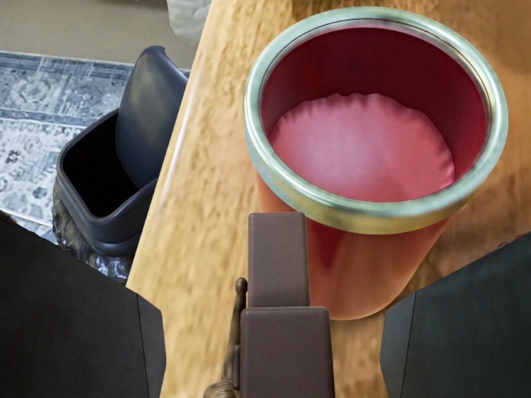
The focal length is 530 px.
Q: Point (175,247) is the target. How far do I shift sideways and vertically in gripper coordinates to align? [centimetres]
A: You'd move 4.5 centimeters left and 6.7 centimeters down.
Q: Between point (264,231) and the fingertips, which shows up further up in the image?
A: In the image, point (264,231) appears further up.
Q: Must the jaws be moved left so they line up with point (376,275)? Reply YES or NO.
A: NO
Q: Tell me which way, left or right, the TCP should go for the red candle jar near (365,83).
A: Right, that's it.
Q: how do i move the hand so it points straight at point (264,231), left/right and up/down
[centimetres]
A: Correction is 0.1 centimeters left and 0.4 centimeters up.
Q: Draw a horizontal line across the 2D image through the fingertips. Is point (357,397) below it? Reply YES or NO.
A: YES.
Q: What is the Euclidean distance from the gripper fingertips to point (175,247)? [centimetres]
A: 16.9 centimeters in a straight line.
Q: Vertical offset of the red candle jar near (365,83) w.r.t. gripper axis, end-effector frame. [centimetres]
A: Nudge it 1.7 centimeters up.
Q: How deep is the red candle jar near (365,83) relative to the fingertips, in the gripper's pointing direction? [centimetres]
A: About 11.4 centimeters along the axis.
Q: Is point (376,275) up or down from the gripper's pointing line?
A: Shift down.
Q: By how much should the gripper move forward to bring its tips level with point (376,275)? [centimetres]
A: Estimated 7.5 centimeters.
